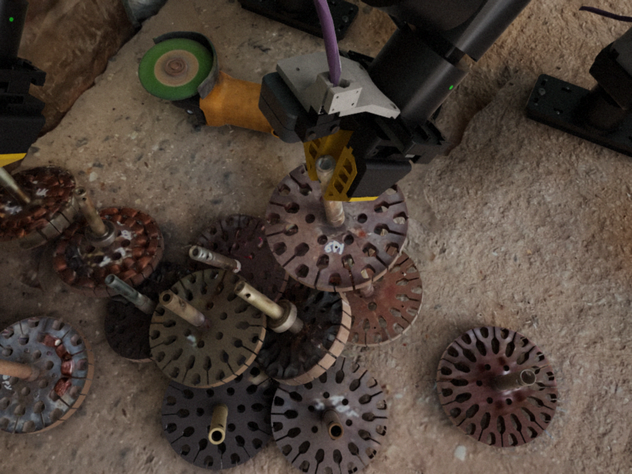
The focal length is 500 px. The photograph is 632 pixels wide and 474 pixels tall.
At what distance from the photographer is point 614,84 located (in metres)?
0.62

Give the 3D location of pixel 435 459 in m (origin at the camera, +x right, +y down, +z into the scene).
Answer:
(0.143, 0.266, 0.595)

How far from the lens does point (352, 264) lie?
560 mm

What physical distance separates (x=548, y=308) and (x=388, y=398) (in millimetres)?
244

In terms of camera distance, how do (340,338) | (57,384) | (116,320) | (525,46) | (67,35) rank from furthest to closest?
1. (525,46)
2. (67,35)
3. (116,320)
4. (57,384)
5. (340,338)

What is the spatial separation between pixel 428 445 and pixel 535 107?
1.639 feet

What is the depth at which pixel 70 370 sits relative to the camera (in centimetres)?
60.4

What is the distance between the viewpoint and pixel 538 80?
75.2 cm

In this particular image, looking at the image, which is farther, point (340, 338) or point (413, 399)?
point (413, 399)

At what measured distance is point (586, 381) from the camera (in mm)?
623

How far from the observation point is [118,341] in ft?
2.06

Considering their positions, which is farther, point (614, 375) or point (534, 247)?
point (534, 247)

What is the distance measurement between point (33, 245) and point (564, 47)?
84.5 cm

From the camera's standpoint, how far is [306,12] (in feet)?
2.62

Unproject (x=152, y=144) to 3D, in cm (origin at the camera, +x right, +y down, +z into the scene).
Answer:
(-24.9, -14.0, 75.7)

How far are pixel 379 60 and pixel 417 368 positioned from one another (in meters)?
0.42

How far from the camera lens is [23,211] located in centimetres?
66.3
